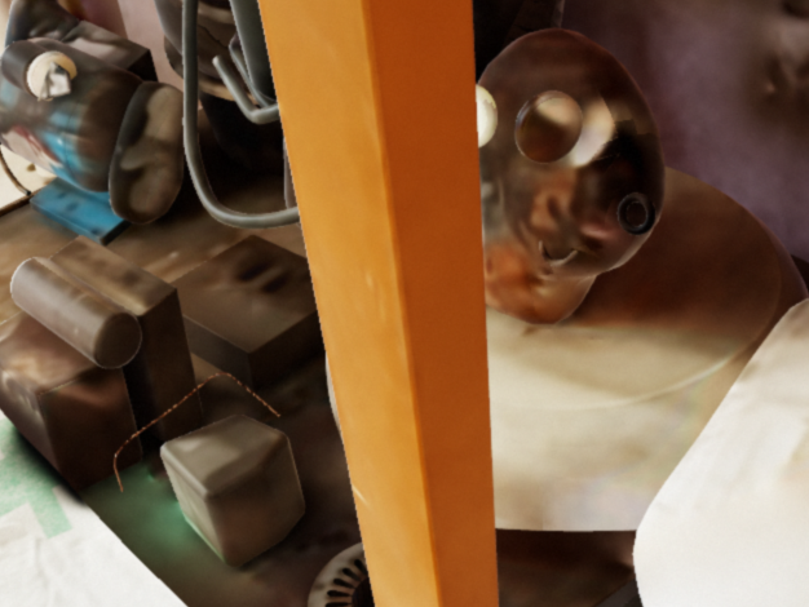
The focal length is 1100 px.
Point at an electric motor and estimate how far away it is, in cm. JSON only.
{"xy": [63, 102], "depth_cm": 95.5}
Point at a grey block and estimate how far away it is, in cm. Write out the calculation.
Location: (207, 468)
Edge pixels: (214, 422), (265, 549)
Size in the image = √((265 - 214)² + (549 - 422)²) = 137 px
Actual size ≈ 9.2 cm
Depth = focal length · actual size / size in the image = 1100 · 9.2 / 137 = 73.9 cm
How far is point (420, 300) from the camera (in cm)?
35.6
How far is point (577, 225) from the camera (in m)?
0.609
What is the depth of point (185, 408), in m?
0.812
